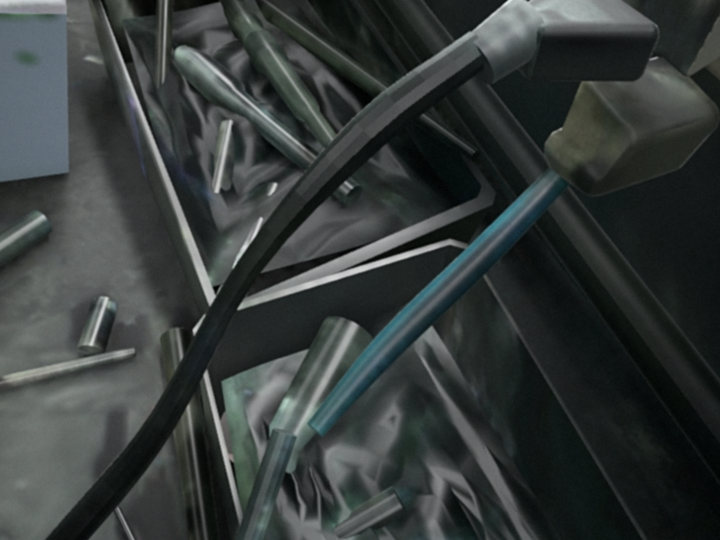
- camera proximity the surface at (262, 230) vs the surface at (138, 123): the surface at (262, 230)
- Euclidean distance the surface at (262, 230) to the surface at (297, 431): 9.8 cm
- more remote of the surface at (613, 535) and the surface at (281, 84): the surface at (281, 84)
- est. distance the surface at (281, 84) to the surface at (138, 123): 6.9 cm
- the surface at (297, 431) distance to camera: 25.7 cm
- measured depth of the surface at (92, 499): 21.4 cm
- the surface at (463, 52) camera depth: 17.3 cm
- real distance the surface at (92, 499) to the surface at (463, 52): 15.4 cm
